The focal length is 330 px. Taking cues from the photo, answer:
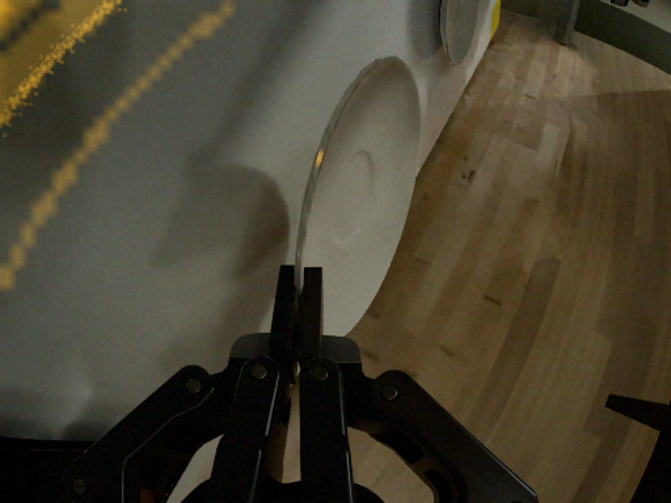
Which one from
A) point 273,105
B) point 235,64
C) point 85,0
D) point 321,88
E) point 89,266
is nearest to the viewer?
point 85,0

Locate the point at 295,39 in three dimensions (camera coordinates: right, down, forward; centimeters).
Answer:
(-2.3, -12.0, 16.1)

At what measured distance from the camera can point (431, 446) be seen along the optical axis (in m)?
0.071

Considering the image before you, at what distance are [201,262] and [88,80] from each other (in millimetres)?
115

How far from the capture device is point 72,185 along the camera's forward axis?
0.096 m

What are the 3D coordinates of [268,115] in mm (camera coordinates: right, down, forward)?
(-38, -76, 173)

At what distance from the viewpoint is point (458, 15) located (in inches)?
13.33

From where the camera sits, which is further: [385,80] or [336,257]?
[336,257]

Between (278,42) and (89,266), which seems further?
(278,42)

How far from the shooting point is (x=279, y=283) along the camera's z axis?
0.112 meters

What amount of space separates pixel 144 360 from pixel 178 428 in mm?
94

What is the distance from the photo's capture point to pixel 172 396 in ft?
0.258

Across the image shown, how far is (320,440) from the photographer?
0.071 metres

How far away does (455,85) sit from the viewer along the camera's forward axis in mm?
469

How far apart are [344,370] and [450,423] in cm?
3.4

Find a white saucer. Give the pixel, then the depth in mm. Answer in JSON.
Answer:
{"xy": [367, 232], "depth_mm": 204}

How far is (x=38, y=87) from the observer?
6.9 centimetres

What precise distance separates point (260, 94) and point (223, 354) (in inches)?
7.08
